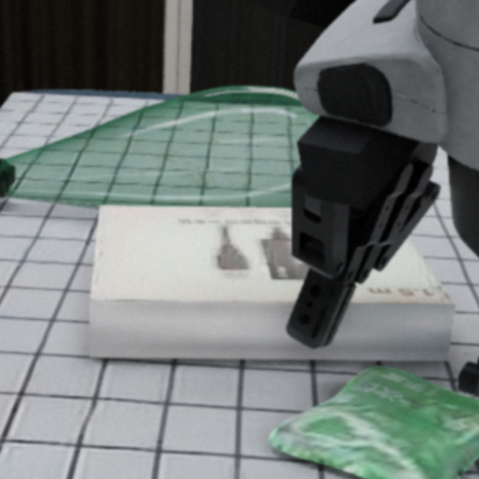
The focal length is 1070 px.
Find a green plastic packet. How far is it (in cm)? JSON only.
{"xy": [406, 449], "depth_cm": 49.4}
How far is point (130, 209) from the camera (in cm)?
72.6
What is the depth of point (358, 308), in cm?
58.9
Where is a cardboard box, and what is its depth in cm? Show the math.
Location: (248, 337)
Edge pixels: (89, 332), (450, 336)
Apparent size = √((450 − 89)² + (336 − 332)²) = 361 px
True size ≈ 20.1 cm
Distance from the camera = focal length × true size ÷ apparent size = 1070 × 20.1 ÷ 361 = 59.6 cm
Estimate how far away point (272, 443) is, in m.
0.513
